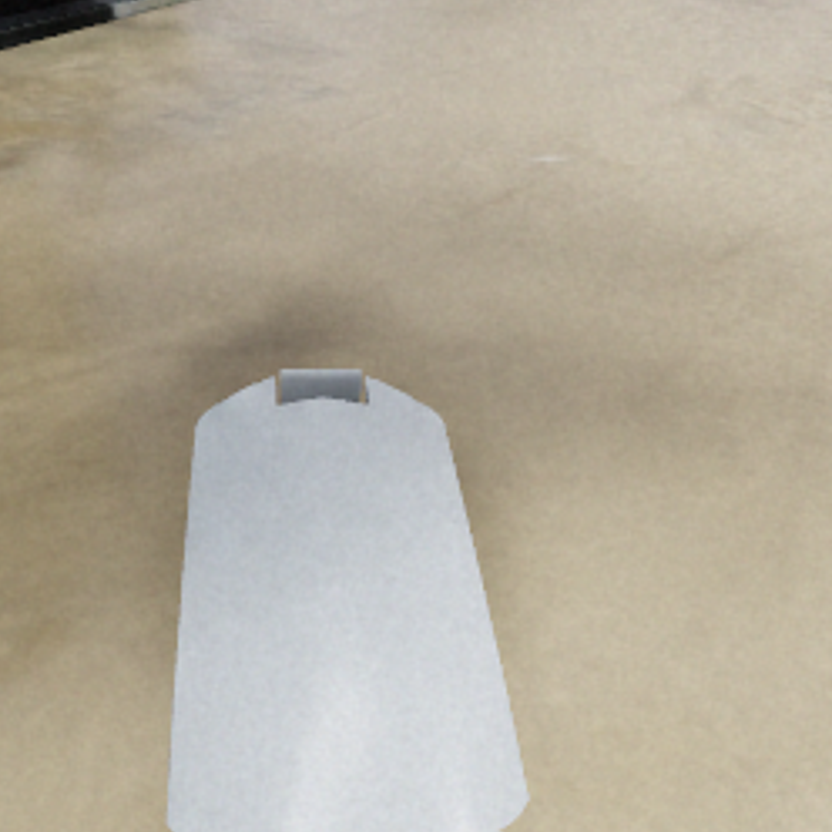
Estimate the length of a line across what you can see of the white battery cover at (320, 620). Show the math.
True size ≈ 2.7 cm
Opposite edges: (178, 620), (488, 620)
Size in pixels = 488 - 178 = 310 px
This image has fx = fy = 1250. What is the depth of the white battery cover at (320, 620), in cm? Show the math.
Distance from the camera = focal length · true size / size in pixels = 1250 · 2.7 / 310 = 10.9 cm
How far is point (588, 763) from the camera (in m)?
0.100
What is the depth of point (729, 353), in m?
0.174
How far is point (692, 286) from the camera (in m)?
0.196
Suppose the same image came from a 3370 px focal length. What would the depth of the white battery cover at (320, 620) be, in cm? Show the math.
Distance from the camera = focal length · true size / size in pixels = 3370 · 2.7 / 310 = 29.4 cm
